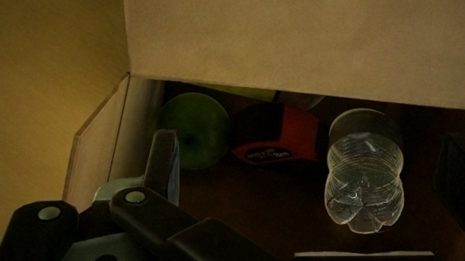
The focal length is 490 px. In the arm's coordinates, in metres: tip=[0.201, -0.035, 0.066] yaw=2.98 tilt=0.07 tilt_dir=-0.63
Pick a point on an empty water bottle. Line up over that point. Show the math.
Empty water bottle: pixel (360, 192)
Where the gripper would land: (281, 65)
Offset right in the image ≈ 0.075 m
Offset up in the image ≈ -0.120 m
Image right, in the arm's axes = (cos(yaw), sin(yaw)) = (cos(2.98), sin(2.98)) = (-0.987, 0.161)
Image up, in the arm's axes = (-sin(yaw), cos(yaw)) = (-0.161, -0.987)
Move = offset right × image right + offset up × image up = 0.075 × (-0.987, 0.161) + (-0.120) × (-0.161, -0.987) = (-0.055, 0.131) m
New position = tip + move = (0.201, -0.035) + (-0.055, 0.131) = (0.146, 0.096) m
Distance to move = √((-0.055)² + 0.131²) = 0.142 m
Lined up before moving (within 0.02 m)? 0.142 ≥ 0.02, so no
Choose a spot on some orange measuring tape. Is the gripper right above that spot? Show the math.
Orange measuring tape: pixel (270, 148)
Where the gripper would land: (281, 65)
Offset right in the image ≈ 0.012 m (measured in the arm's xy plane; from this camera angle, the point appears left of the landing spot)
Offset up in the image ≈ -0.123 m
Image right, in the arm's axes = (cos(yaw), sin(yaw)) = (cos(2.98), sin(2.98)) = (-0.987, 0.161)
Image up, in the arm's axes = (-sin(yaw), cos(yaw)) = (-0.161, -0.987)
Move = offset right × image right + offset up × image up = 0.012 × (-0.987, 0.161) + (-0.123) × (-0.161, -0.987) = (0.008, 0.123) m
New position = tip + move = (0.201, -0.035) + (0.008, 0.123) = (0.209, 0.088) m
Distance to move = √(0.008² + 0.123²) = 0.123 m
Lined up (within 0.02 m)? 0.123 ≥ 0.02, so no
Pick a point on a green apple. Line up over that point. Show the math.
Green apple: pixel (191, 121)
Where the gripper would land: (281, 65)
Offset right in the image ≈ -0.062 m
Offset up in the image ≈ -0.104 m
Image right, in the arm's axes = (cos(yaw), sin(yaw)) = (cos(2.98), sin(2.98)) = (-0.987, 0.161)
Image up, in the arm's axes = (-sin(yaw), cos(yaw)) = (-0.161, -0.987)
Move = offset right × image right + offset up × image up = -0.062 × (-0.987, 0.161) + (-0.104) × (-0.161, -0.987) = (0.078, 0.093) m
New position = tip + move = (0.201, -0.035) + (0.078, 0.093) = (0.279, 0.058) m
Distance to move = √(0.078² + 0.093²) = 0.121 m
Lined up before moving (within 0.02 m)? 0.121 ≥ 0.02, so no
